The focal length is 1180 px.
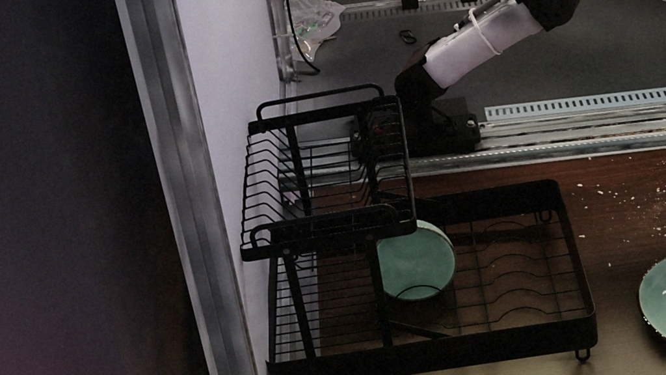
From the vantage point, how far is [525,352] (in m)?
1.413

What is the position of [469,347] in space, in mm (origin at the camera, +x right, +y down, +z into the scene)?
(163, 191, 1407)

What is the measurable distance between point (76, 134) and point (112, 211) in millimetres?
111

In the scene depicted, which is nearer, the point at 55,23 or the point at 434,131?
the point at 55,23

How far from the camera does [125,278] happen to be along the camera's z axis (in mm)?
1034

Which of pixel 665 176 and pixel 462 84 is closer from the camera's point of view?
pixel 665 176

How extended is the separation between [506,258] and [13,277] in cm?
82.7

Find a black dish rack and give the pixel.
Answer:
(386, 217)

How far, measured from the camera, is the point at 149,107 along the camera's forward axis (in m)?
0.872

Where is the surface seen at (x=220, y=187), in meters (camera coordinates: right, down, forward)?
(-0.116, 0.000, 1.217)

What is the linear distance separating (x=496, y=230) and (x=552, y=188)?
99 millimetres

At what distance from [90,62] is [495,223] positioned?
0.785m

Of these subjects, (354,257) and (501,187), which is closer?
(354,257)

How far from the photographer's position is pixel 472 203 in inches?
64.23

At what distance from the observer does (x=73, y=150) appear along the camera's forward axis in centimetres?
90.6

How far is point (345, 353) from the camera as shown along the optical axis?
1410 millimetres

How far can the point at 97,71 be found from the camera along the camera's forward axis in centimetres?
101.3

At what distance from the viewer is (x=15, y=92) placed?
0.834 m
